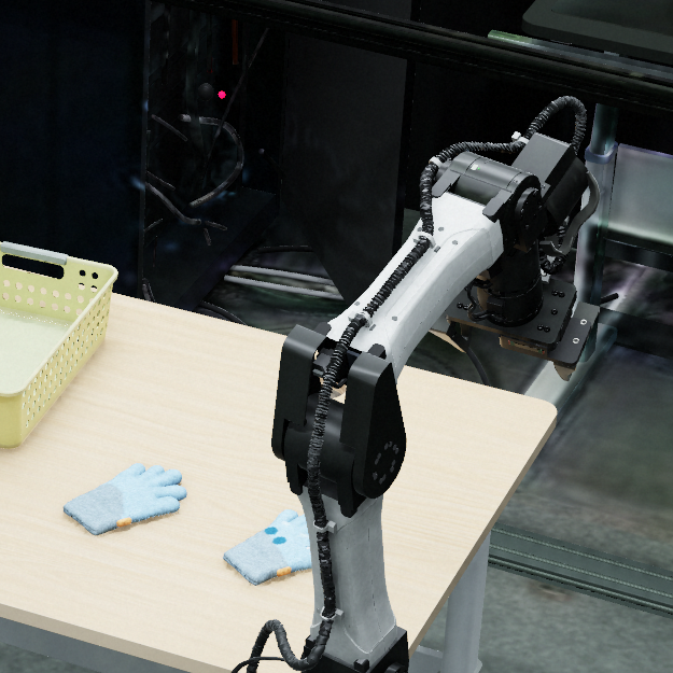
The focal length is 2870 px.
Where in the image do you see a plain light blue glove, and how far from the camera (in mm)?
(138, 484), 2929 mm

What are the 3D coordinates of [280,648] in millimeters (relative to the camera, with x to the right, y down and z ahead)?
(-48, 265, 2443)

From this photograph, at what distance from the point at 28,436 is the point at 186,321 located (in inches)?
11.86

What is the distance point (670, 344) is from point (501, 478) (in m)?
1.539

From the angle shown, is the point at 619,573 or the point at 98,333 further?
the point at 619,573

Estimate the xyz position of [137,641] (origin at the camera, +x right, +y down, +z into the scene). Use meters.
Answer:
(-0.189, 0.289, 2.724)

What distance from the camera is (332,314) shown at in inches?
178.20

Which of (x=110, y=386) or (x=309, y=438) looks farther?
(x=110, y=386)

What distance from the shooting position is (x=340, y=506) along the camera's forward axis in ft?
7.622

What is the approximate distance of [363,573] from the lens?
2.394 metres

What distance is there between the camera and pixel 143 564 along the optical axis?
9.292 ft

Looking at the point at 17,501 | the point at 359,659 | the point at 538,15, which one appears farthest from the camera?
the point at 538,15

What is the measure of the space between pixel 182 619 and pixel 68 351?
1.416 ft

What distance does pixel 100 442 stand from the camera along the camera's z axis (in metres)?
3.020

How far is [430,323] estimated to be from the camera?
7.661 feet

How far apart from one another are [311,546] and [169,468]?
2.018 ft

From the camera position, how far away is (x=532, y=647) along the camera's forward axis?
3.799 meters

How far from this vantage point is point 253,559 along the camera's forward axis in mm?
2832
